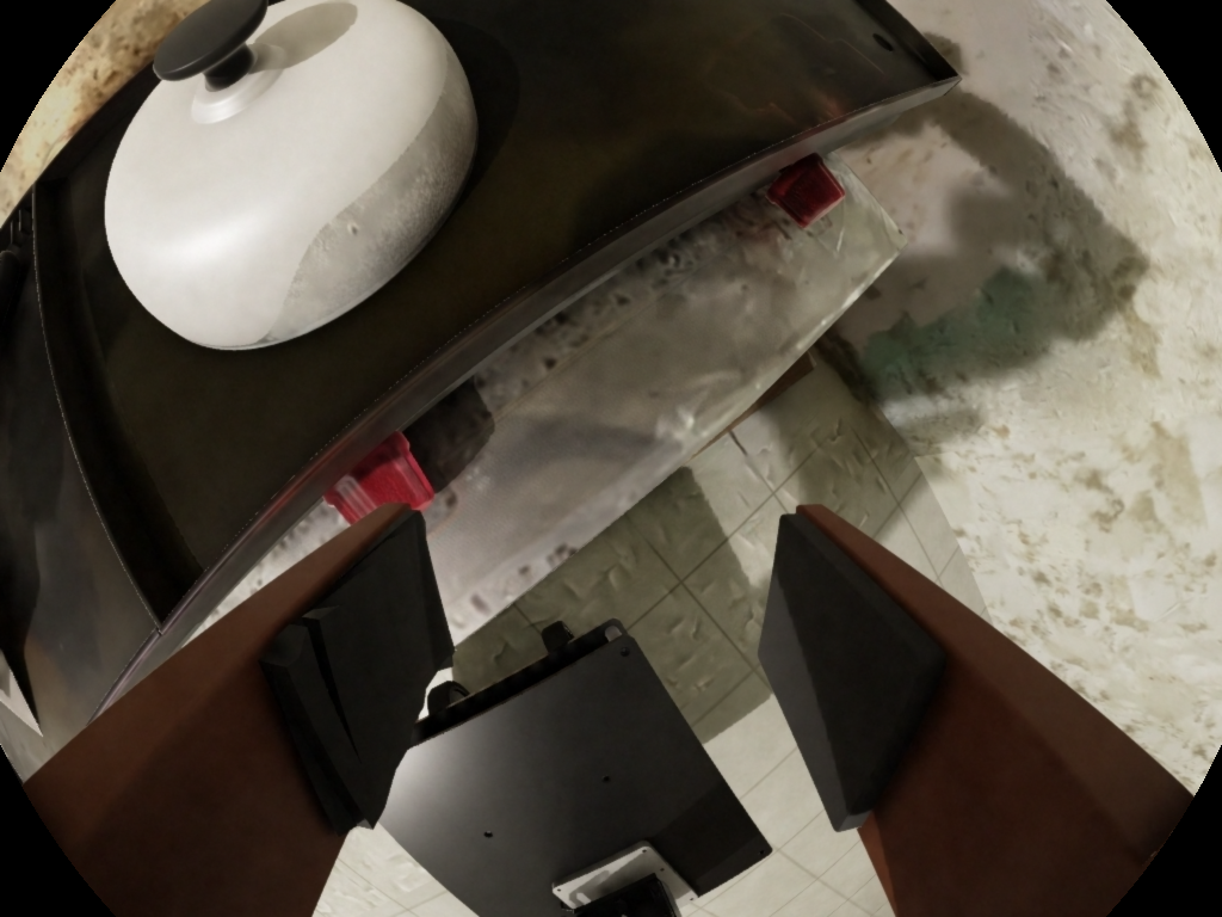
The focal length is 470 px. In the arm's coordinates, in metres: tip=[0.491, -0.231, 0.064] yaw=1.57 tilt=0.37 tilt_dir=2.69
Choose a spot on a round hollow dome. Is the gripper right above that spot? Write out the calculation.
Round hollow dome: at (252, 159)
Going straight down, the gripper lands at: (550, 530)
Offset right in the picture ≈ -0.096 m
Offset up in the picture ≈ 0.104 m
Picture right, in the arm's axes = (cos(yaw), sin(yaw)) = (cos(1.57), sin(1.57)) = (0.001, 1.000)
Picture up, in the arm's axes = (-sin(yaw), cos(yaw)) = (-1.000, 0.001)
Move = offset right × picture right + offset up × picture up = -0.096 × (0.001, 1.000) + 0.104 × (-1.000, 0.001) = (-0.104, -0.096) m
Target = tip + move = (0.491, -0.231) + (-0.104, -0.096) = (0.387, -0.327) m
Distance to move = √((-0.104)² + (-0.096)²) = 0.142 m
Lined up (within 0.02 m)? 0.142 ≥ 0.02, so no
